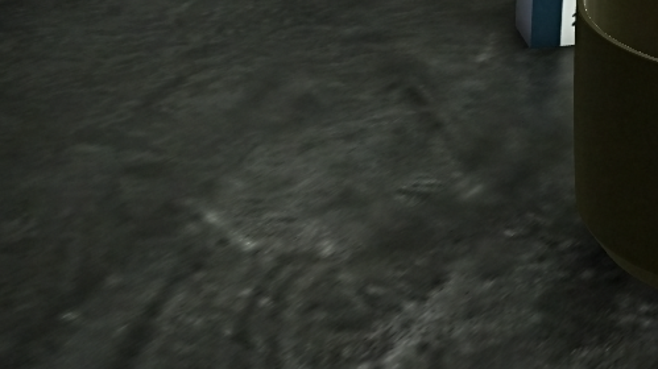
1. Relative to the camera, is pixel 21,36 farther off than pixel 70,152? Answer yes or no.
Yes.
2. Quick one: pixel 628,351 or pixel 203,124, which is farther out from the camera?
pixel 203,124
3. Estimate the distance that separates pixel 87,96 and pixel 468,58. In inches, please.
7.0
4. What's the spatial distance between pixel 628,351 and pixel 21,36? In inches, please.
14.3
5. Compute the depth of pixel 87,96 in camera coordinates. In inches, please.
20.5
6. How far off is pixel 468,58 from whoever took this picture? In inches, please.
21.0
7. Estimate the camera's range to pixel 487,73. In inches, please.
20.5
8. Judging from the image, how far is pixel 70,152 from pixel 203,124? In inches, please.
2.2
